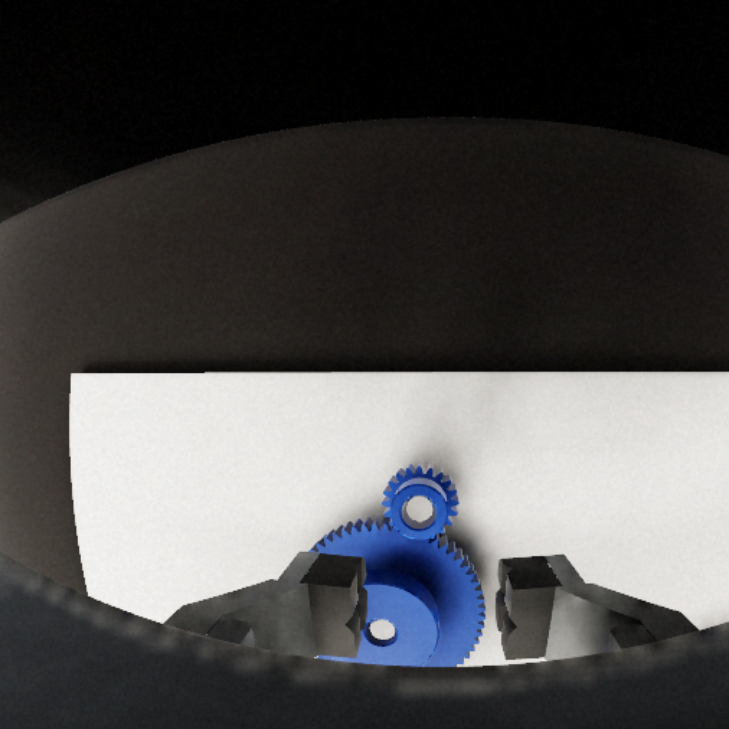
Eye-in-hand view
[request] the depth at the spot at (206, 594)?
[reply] 13.0 centimetres.
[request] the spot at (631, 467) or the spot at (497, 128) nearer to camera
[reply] The spot at (631, 467).
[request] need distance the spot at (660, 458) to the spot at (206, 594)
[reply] 17.1 centimetres.
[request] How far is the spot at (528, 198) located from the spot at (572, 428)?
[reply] 8.5 centimetres.
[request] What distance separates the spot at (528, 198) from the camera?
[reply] 13.3 centimetres.
